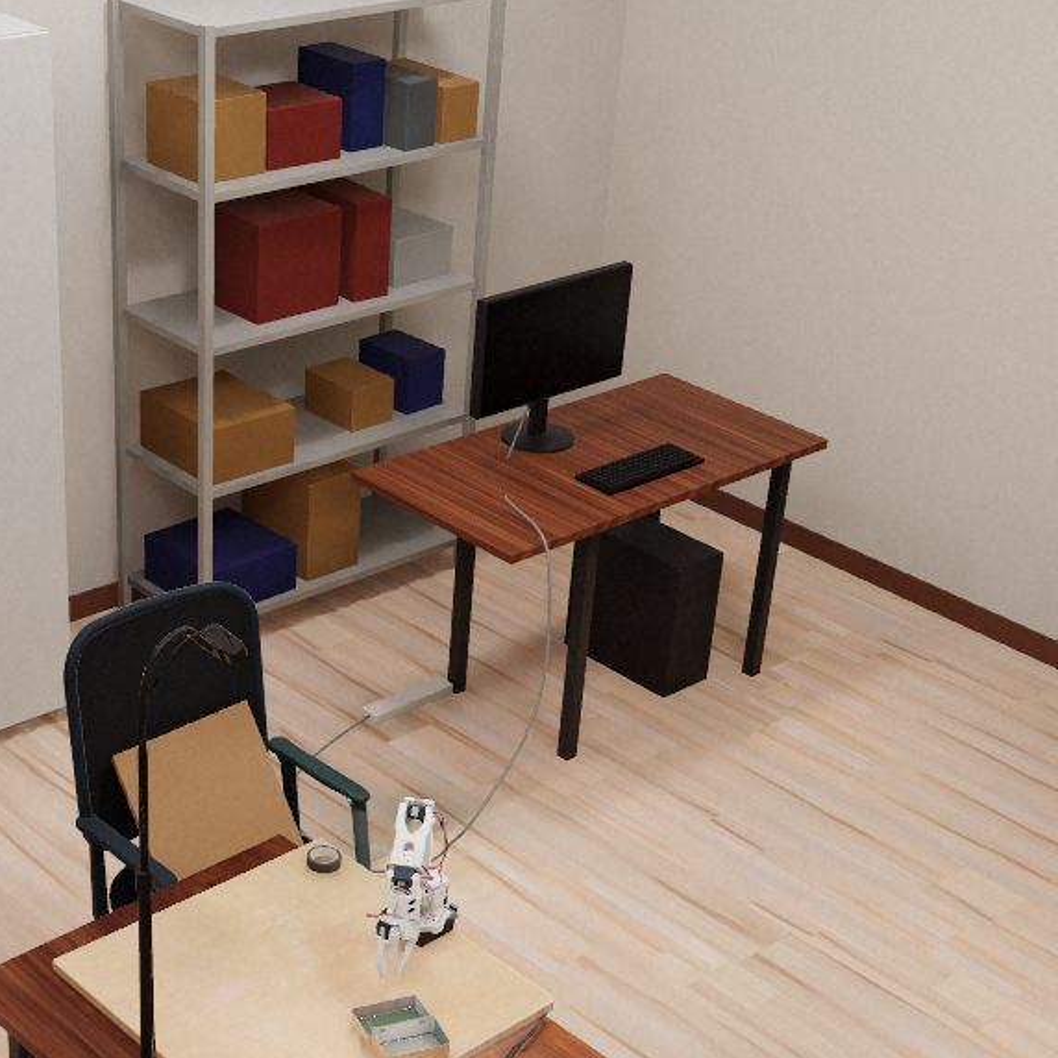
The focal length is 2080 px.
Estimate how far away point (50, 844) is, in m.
5.166
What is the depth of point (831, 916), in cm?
502.0
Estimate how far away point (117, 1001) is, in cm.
343.4
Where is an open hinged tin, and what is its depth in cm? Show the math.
Location: (394, 1033)
Opposite edges: (366, 1043), (440, 1026)
Apparent size = √((440 - 366)² + (1043 - 1026)²) = 76 px
Actual size ≈ 12.3 cm
Distance from the camera = focal length × actual size / apparent size = 2080 × 12.3 / 76 = 336.6 cm
